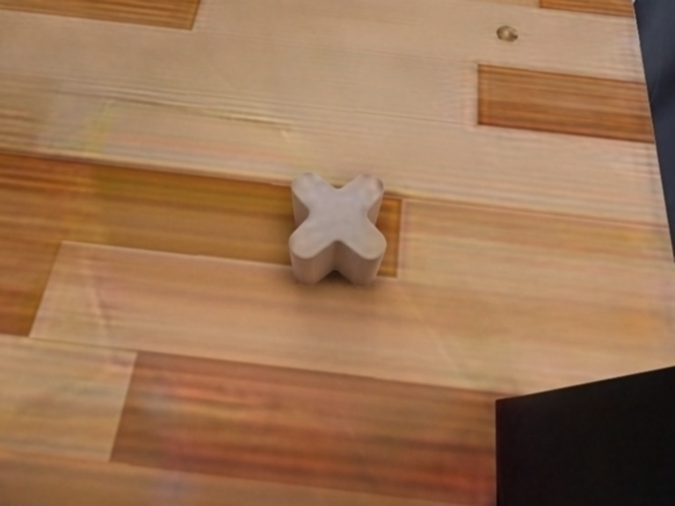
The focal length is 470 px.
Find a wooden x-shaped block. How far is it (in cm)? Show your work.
Position in the image: (322, 233)
Endpoints: (297, 228), (377, 229)
Apparent size = sqrt((377 - 297)^2 + (229 - 228)^2) = 80 px
True size: about 2.1 cm
Distance from the camera = focal length * true size / apparent size = 470 * 2.1 / 80 = 12.3 cm
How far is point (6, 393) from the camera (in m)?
0.13
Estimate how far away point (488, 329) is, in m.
0.14
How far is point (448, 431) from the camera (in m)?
0.13
